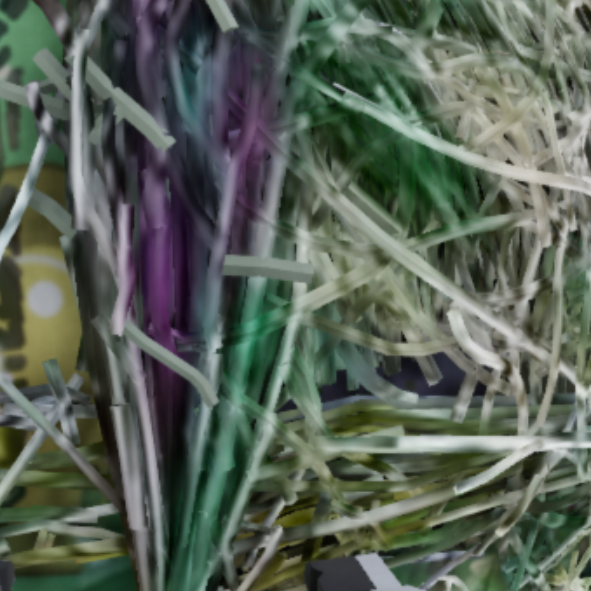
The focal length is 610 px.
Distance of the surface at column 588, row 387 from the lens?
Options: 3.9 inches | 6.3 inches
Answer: 6.3 inches
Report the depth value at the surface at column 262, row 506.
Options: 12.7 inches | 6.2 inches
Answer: 6.2 inches
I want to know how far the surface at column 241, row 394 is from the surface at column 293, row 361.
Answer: 0.6 inches
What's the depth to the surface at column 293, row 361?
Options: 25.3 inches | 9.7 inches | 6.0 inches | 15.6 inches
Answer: 6.0 inches
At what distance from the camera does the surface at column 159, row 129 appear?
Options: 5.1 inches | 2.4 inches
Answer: 5.1 inches
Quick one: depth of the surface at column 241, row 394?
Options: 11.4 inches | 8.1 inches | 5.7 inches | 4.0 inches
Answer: 5.7 inches
